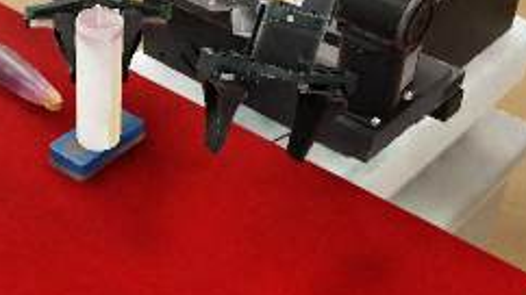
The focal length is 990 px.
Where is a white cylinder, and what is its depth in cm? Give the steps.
Pixel: (103, 63)
Edges: (76, 77), (121, 77)
Apparent size = 121 - 76 = 45 px
True size ≈ 4.8 cm
Distance from the camera = focal length * true size / apparent size = 990 * 4.8 / 45 = 105.6 cm
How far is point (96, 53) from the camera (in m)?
1.028
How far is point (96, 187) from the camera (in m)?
1.097
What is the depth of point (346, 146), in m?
1.098
